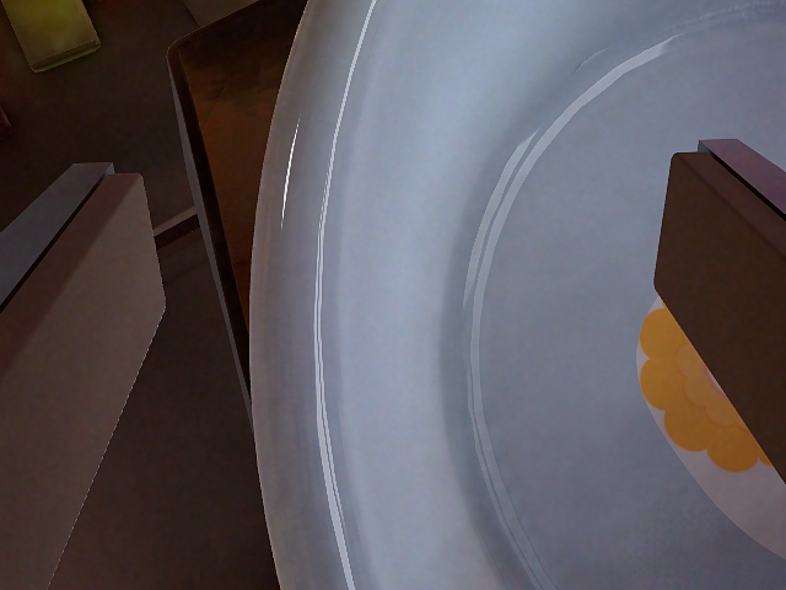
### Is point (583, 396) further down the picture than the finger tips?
yes

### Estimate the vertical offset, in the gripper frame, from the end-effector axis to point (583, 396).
down 12.3 cm

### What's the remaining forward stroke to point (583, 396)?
13.9 cm

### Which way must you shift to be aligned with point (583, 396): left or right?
right

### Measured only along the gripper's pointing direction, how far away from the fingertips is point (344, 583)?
1.6 cm

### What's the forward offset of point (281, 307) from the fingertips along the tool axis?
4.4 cm

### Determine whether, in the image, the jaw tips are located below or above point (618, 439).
above

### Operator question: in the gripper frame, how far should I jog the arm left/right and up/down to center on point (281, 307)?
left 1.9 cm / down 3.3 cm

